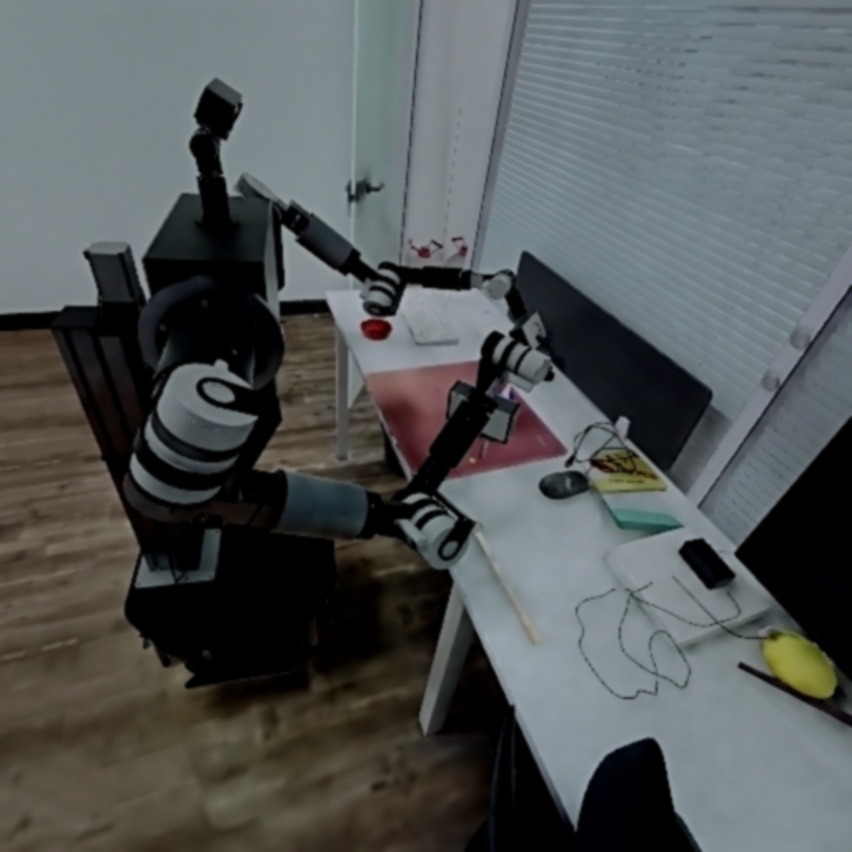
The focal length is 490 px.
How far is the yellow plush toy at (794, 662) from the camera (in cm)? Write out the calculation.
Real span: about 7.9 cm
Edge pixels: (783, 682), (809, 640)
Span in pixels = sqrt((809 - 783)^2 + (682 - 640)^2) = 49 px
Distance = focal length * real span / span in pixels = 490 * 7.9 / 49 = 79.0 cm
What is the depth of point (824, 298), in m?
0.817
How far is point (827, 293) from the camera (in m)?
0.812
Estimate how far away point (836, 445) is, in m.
0.703
